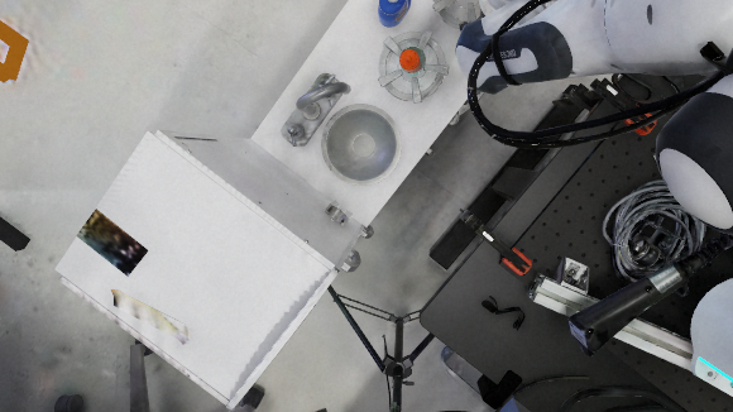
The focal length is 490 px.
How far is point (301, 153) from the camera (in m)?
1.009
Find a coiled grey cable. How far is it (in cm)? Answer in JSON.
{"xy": [619, 248], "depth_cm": 71.1}
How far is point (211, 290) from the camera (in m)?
0.664
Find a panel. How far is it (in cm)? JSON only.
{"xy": [319, 292], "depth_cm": 62.4}
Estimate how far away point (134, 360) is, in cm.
147.6
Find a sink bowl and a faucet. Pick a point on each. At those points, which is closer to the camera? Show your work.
Sink bowl: at (374, 134), depth ≈ 104.9 cm
Faucet: at (344, 89), depth ≈ 85.1 cm
Depths: 85.1 < 104.9
Answer: faucet
